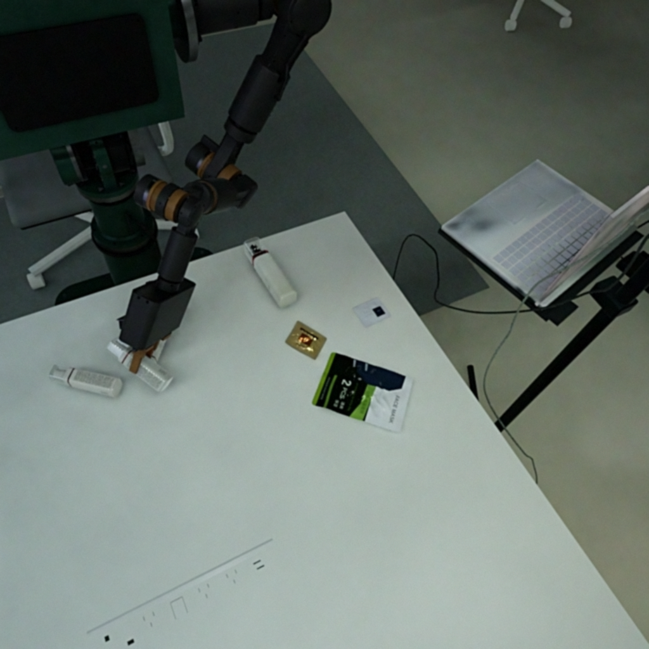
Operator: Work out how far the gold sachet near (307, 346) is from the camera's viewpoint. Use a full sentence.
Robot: Judging by eye, the gold sachet near (307, 346) is 103.3 centimetres from the camera.
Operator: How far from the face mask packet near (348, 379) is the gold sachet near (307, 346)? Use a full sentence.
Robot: From the gold sachet near (307, 346) to the face mask packet near (348, 379) it is 10.2 centimetres.
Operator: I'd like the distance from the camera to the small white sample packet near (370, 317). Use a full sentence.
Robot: Measured from the camera, the small white sample packet near (370, 317) is 108.3 centimetres away.
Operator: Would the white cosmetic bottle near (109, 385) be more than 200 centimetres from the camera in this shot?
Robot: No.
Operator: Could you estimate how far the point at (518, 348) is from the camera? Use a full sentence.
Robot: Judging by eye, the point at (518, 348) is 196.9 centimetres from the camera.
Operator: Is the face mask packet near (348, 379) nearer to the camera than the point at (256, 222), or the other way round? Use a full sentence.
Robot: Of the face mask packet near (348, 379) and the point at (256, 222), the one nearer the lens is the face mask packet near (348, 379).
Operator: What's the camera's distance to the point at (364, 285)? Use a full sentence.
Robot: The estimated depth of the point at (364, 285) from the camera is 112.8 centimetres.
